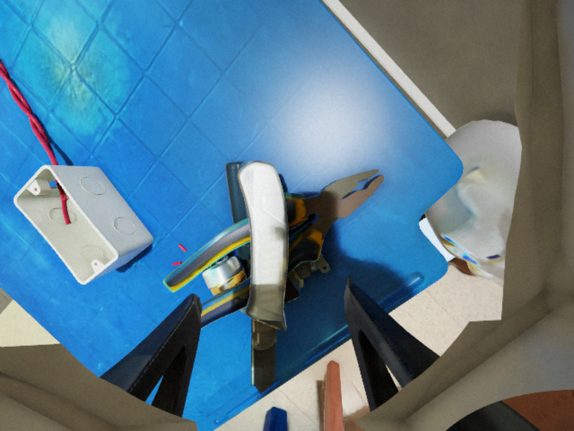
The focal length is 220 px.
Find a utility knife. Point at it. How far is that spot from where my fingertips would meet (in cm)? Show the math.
Where the fingertips would meet: at (273, 297), depth: about 10.4 cm
Utility knife: at (275, 251), depth: about 16.3 cm
Forward = object depth - fingertip depth = 16.3 - 10.4 = 5.9 cm
Right of the fingertips: about -0.2 cm
Down from the fingertips: about -1.1 cm
Straight-line distance = sqrt(forward^2 + right^2 + down^2) = sqrt(5.9^2 + (-0.2)^2 + (-1.1)^2) = 6.0 cm
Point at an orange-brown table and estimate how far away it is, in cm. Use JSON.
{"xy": [331, 379], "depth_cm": 73.6}
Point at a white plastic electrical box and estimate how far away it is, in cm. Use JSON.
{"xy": [110, 241], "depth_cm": 19.7}
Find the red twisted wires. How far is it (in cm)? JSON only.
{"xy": [50, 152], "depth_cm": 21.9}
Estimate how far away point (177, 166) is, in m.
0.220
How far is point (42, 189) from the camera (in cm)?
19.8
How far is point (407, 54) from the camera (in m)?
0.471
